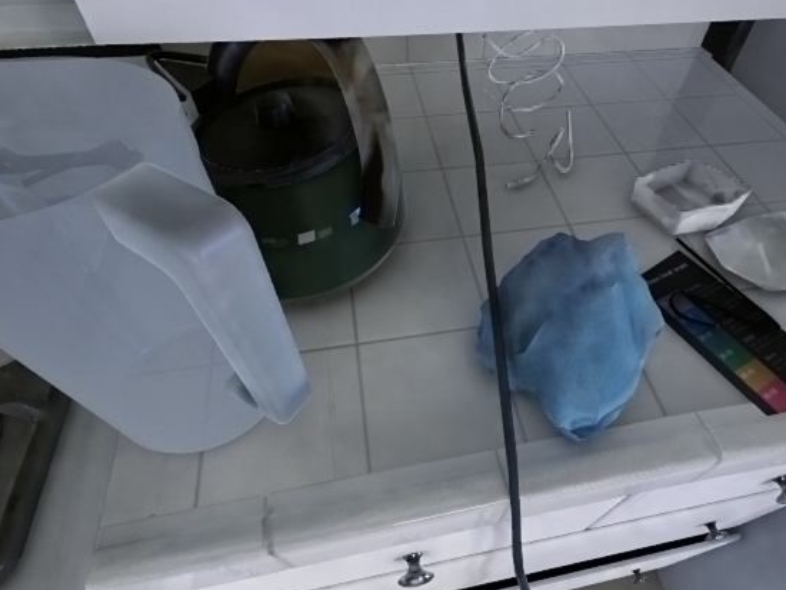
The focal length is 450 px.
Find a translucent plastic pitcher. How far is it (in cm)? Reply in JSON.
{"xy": [86, 185], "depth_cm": 26.0}
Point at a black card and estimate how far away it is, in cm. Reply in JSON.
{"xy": [733, 349], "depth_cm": 37.9}
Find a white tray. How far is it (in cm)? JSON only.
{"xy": [682, 202], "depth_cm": 48.4}
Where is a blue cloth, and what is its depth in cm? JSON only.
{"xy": [568, 313], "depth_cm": 29.2}
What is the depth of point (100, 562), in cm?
26.9
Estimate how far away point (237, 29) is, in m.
0.26
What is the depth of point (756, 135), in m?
0.58
